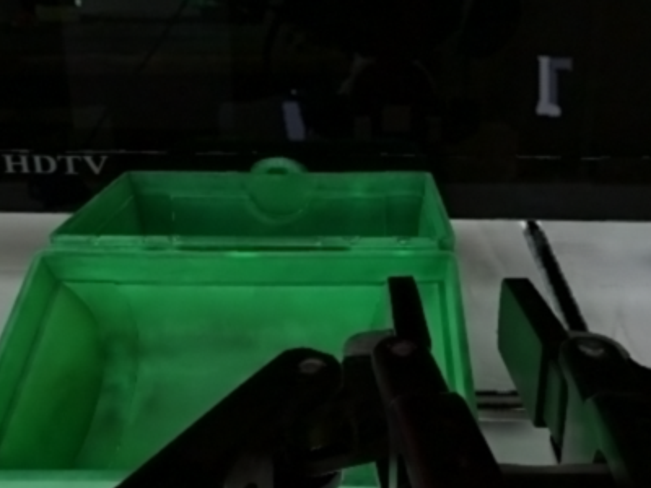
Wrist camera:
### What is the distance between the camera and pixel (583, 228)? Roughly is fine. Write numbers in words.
fifteen inches

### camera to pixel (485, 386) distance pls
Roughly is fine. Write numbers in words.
nine inches

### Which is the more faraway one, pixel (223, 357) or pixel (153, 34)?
pixel (153, 34)

